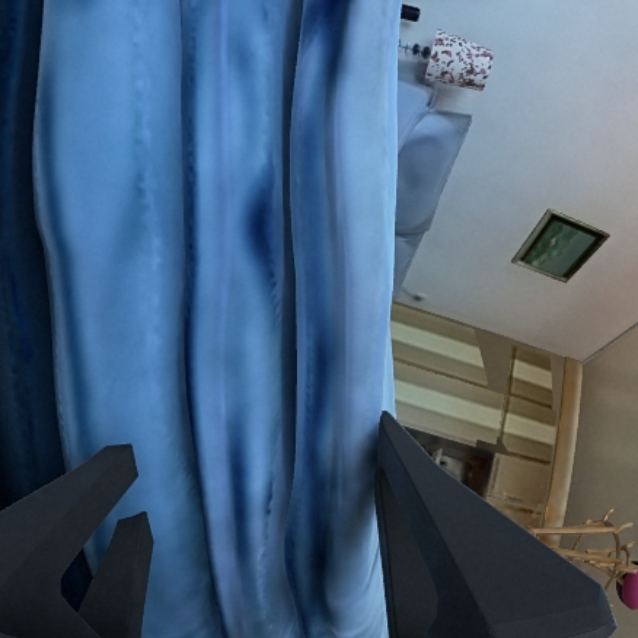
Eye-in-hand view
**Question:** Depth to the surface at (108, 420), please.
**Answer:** 93 millimeters

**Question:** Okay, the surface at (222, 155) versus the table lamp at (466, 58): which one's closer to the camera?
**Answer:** the surface at (222, 155)

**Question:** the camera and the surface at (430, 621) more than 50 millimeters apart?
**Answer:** yes

